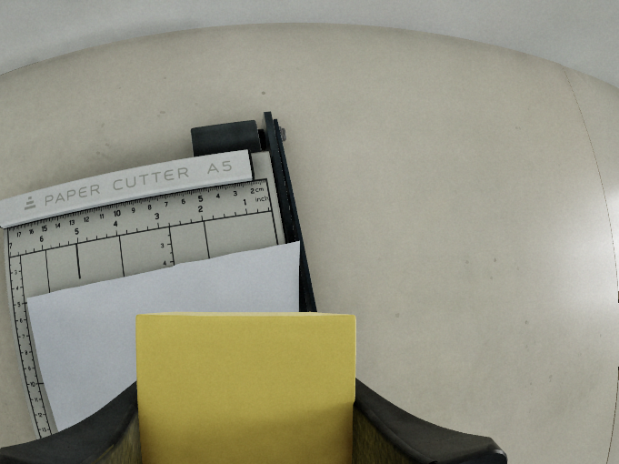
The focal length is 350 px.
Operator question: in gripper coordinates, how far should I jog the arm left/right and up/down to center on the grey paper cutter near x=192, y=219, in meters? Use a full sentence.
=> To center the grey paper cutter near x=192, y=219 on the tool axis, the gripper moves 0.027 meters to the left and 0.052 meters up.
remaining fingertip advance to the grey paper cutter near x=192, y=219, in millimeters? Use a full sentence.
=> The along-axis distance from the fingertips to the grey paper cutter near x=192, y=219 works out to 93 millimeters.
